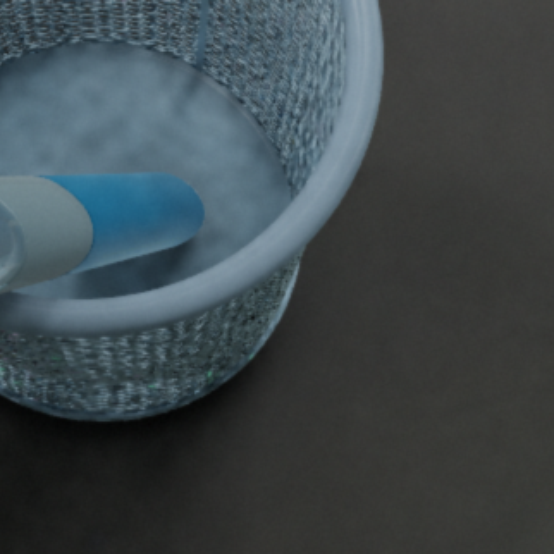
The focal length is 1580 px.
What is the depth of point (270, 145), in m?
0.330
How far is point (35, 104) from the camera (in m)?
0.326
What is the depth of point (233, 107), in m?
0.331
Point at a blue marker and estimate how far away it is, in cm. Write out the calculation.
Pixel: (133, 219)
Endpoints: (115, 173), (136, 255)
Span in the image = √((136 - 115)² + (255 - 173)²) = 85 px
Real span ≈ 1.4 cm
Distance = focal length × real span / span in the image = 1580 × 1.4 / 85 = 26.0 cm
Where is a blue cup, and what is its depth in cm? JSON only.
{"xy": [167, 362], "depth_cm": 26.9}
